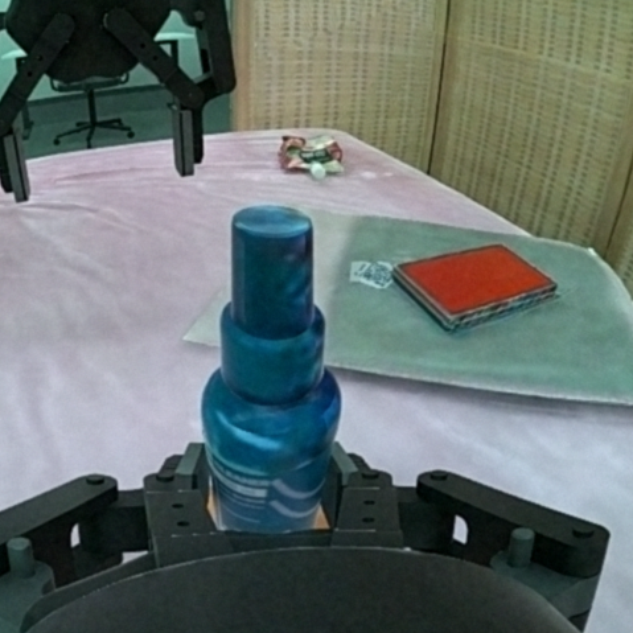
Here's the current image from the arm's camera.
Query: Which is closer to where the photo was taken from, the blue spray bottle located at (x=271, y=442) or the spot at pixel (x=418, y=210)? Answer in JSON.
Result: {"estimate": "blue spray bottle located at (x=271, y=442)"}
Query: Report the depth value at the spot at pixel (x=24, y=469). Answer in centimetres. Answer in JSON.
Result: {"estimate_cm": 22.2}
Query: So how far away from us is the spot at pixel (x=180, y=156) in this picture in centimetres? Answer in JSON.
Result: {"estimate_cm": 24.1}
Query: What is the distance between the camera and the spot at pixel (x=190, y=209) in centimetres? Answer in JSON.
Result: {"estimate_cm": 51.4}
Query: Depth of the spot at pixel (x=333, y=508) from the viewer in centimetres? Answer in JSON.
Result: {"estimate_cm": 13.8}
